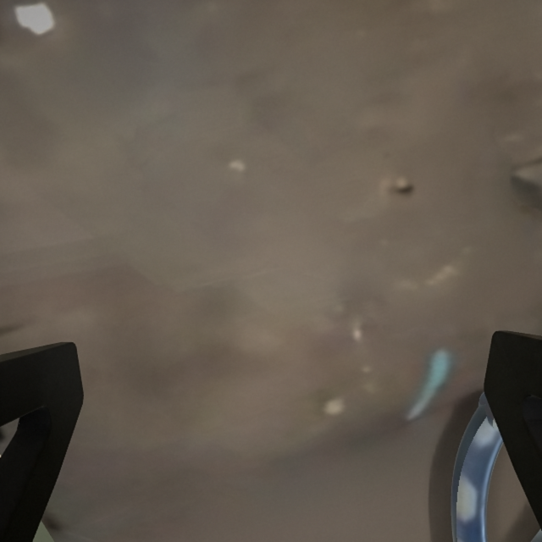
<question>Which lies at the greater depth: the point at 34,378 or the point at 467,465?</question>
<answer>the point at 467,465</answer>
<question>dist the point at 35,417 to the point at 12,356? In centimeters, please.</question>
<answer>1.6 cm</answer>
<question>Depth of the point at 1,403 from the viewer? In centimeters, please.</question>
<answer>7.2 cm</answer>
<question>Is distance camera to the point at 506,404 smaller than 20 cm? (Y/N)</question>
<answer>Y</answer>
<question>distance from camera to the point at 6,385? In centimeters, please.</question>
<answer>7.3 cm</answer>
